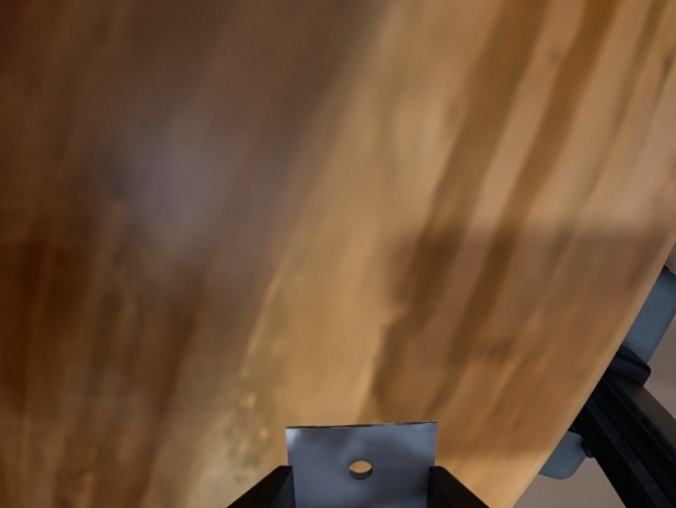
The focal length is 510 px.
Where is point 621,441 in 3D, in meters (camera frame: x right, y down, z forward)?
(0.373, 0.250, 0.573)

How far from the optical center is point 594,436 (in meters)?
0.640

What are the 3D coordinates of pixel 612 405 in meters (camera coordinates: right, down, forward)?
(0.384, 0.213, 0.622)

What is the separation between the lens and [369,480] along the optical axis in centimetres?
9.6

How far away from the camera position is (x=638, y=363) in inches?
28.49

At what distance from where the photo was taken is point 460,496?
7.6 cm

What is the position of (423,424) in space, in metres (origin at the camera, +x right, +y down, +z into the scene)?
(0.016, 0.033, 0.093)

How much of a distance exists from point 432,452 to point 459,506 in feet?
0.073

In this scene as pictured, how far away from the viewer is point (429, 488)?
0.093 m

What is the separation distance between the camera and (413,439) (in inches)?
3.68

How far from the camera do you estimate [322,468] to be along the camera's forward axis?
0.316 feet

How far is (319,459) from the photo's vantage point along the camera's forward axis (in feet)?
0.315

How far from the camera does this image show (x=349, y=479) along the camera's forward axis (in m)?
0.096
